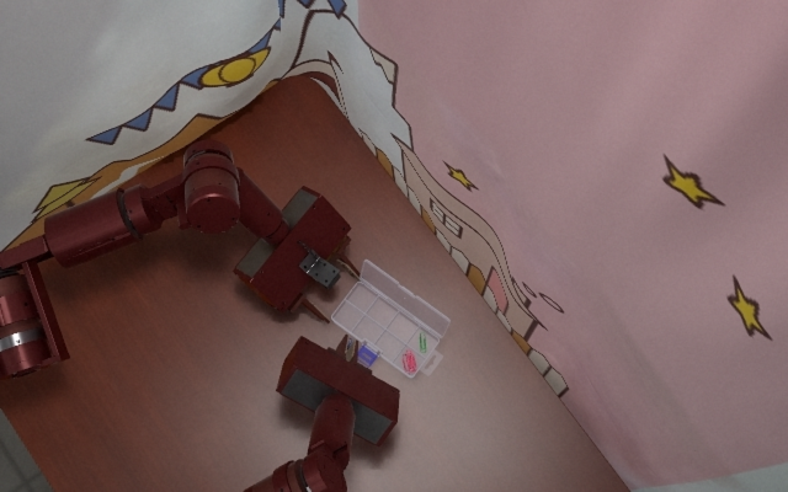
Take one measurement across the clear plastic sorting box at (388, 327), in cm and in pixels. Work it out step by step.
Actual span ≈ 15.3 cm
Edge pixels: (346, 297), (438, 364)
Apparent span = √((438 − 346)² + (364 − 297)²) = 114 px
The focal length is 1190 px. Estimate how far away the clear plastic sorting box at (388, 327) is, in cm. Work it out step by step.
Distance from the camera = focal length × actual span ÷ apparent span = 1190 × 15.3 ÷ 114 = 159.7 cm
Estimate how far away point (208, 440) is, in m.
1.54
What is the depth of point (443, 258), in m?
1.61
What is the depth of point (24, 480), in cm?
226.5
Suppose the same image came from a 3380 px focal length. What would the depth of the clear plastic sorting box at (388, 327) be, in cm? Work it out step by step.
Distance from the camera = focal length × actual span ÷ apparent span = 3380 × 15.3 ÷ 114 = 453.6 cm
